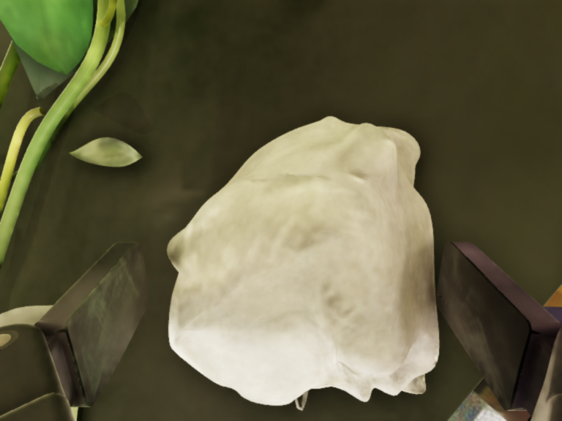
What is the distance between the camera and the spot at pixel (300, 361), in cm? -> It's roughly 10.0 cm from the lens.
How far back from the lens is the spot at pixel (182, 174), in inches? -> It's 6.3 in away.
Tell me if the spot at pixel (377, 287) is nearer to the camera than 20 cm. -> Yes.
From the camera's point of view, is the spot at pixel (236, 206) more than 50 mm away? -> Yes.
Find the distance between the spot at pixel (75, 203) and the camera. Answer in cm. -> Looks like 16.8 cm.
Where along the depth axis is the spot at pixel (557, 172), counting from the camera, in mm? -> It's roughly 134 mm from the lens.
